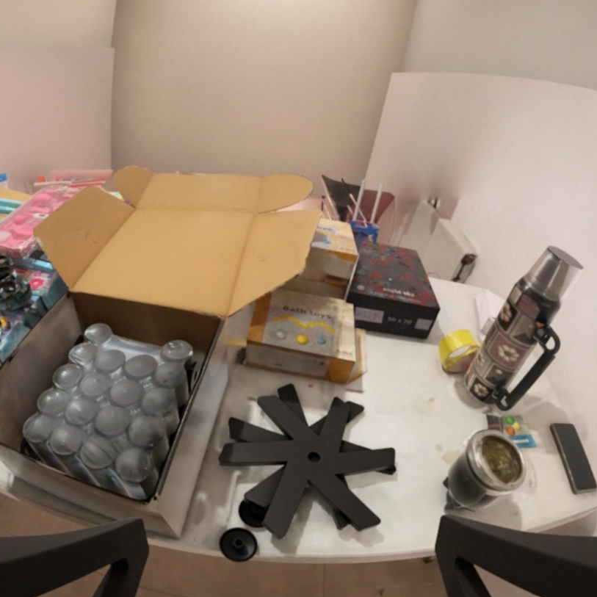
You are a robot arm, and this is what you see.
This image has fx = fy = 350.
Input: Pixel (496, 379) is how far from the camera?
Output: The depth of pixel (496, 379) is 0.535m.
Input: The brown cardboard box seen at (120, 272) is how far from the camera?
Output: The depth of the brown cardboard box seen at (120, 272) is 0.486m.
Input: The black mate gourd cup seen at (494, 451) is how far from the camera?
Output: The depth of the black mate gourd cup seen at (494, 451) is 0.390m.
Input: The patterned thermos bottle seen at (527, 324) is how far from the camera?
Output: The depth of the patterned thermos bottle seen at (527, 324) is 0.457m.
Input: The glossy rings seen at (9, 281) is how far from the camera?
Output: The depth of the glossy rings seen at (9, 281) is 0.399m.
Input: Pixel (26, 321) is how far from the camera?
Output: The depth of pixel (26, 321) is 0.415m.
